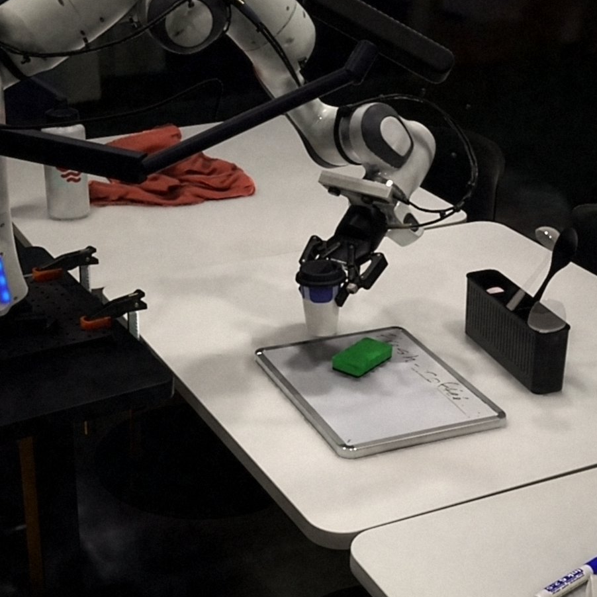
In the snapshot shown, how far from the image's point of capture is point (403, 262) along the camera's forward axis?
8.127 ft

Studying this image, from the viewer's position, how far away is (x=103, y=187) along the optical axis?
2806mm

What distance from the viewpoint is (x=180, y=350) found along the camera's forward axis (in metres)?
2.090

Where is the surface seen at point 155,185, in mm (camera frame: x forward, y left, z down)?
(2828, 324, -257)

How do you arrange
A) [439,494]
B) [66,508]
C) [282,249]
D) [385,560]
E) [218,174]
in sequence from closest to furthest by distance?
1. [385,560]
2. [439,494]
3. [66,508]
4. [282,249]
5. [218,174]

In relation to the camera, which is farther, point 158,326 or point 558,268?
point 158,326

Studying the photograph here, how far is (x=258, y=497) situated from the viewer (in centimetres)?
299.5

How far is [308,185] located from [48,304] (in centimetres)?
103.5

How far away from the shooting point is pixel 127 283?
234.3 cm

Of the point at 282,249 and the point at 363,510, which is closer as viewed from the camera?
the point at 363,510

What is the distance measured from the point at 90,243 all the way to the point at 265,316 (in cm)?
51.3

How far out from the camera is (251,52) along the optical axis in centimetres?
187.3

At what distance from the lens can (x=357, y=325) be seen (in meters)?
2.200

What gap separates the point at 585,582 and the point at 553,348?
49.5 cm

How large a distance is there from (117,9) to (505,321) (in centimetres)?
78.9

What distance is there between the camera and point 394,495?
1.698 meters

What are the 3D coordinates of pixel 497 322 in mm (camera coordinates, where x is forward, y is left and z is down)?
(2054, -329, 40)
